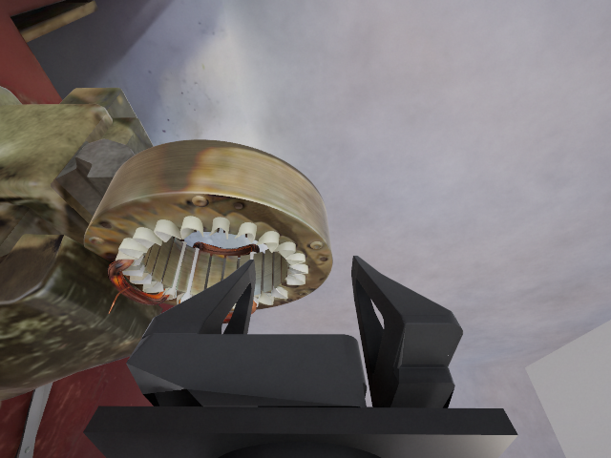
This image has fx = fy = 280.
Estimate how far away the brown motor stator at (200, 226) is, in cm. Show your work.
Real span ≈ 12.0 cm
Edges: (87, 226), (328, 226)
Span in pixels = 328 - 87 = 241 px
Distance = focal length · real span / span in pixels = 280 · 12.0 / 241 = 13.9 cm
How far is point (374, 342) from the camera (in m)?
0.137
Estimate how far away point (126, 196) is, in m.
0.124
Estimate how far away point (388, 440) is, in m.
0.066
